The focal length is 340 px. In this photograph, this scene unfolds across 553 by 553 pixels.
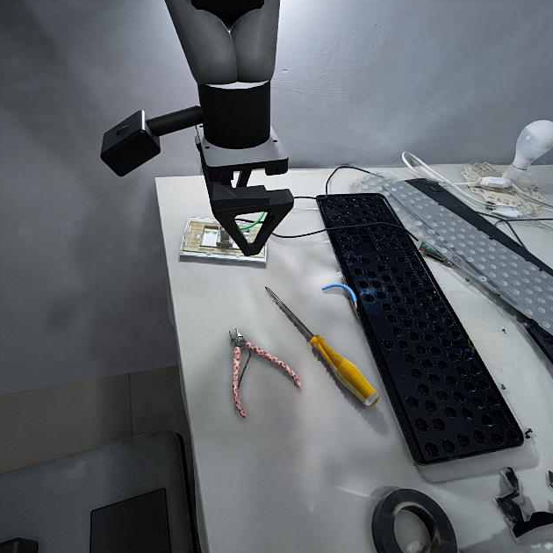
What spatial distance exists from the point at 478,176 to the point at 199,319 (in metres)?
0.679

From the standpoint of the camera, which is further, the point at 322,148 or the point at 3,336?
the point at 3,336

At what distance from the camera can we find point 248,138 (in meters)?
0.271

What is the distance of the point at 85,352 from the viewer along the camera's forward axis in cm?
97.7

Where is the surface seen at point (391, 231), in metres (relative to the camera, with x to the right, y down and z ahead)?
(0.189, -0.074, 0.558)

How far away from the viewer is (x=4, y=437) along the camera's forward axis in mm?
962

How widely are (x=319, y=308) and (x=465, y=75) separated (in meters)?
0.526

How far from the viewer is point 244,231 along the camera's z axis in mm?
533

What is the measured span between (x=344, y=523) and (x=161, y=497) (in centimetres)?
59.0

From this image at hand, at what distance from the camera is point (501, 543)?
306 millimetres

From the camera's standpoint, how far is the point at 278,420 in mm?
355

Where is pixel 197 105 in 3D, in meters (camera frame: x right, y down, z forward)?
(-0.062, -0.135, 0.269)

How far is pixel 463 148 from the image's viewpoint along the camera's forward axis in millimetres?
748

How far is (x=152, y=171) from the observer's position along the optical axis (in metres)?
0.612

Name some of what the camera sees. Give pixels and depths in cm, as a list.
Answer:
- black keyboard shell [430, 362]: 40.8 cm
- translucent keyboard membrane [506, 277]: 50.6 cm
- large yellow screwdriver [363, 390]: 36.3 cm

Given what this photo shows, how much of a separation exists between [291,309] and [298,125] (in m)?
0.356

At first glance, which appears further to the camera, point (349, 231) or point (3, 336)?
point (3, 336)

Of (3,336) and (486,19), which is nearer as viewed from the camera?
(486,19)
